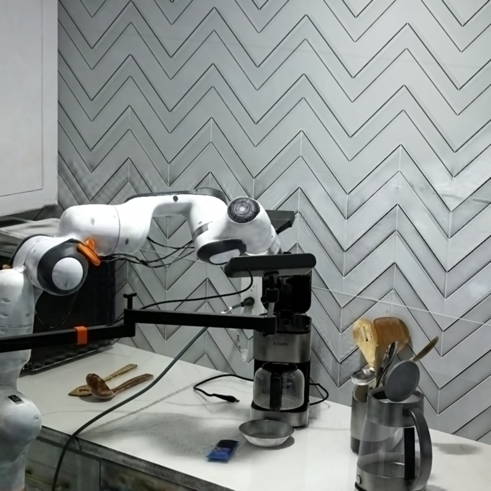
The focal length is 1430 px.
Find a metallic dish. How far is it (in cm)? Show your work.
Position in the image: (271, 432)
Endpoints: (241, 432), (293, 432)
Span in pixels = 293 − 241 = 52 px
Real span ≈ 12.4 cm
Depth = focal length × real span ÷ span in pixels = 1430 × 12.4 ÷ 52 = 341.0 cm
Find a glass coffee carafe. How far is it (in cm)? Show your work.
Position in the image: (281, 377)
Endpoints: (253, 386), (303, 388)
Span in pixels = √((303 − 253)² + (388 − 386)²) = 50 px
Real span ≈ 12.4 cm
Depth = focal length × real span ÷ span in pixels = 1430 × 12.4 ÷ 50 = 354.6 cm
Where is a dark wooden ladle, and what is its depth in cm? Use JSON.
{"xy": [104, 391], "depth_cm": 365.0}
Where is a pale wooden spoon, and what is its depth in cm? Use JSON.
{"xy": [369, 356], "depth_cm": 351.6}
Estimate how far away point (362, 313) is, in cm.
362.6
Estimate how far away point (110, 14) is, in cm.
400.2
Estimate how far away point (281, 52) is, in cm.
365.5
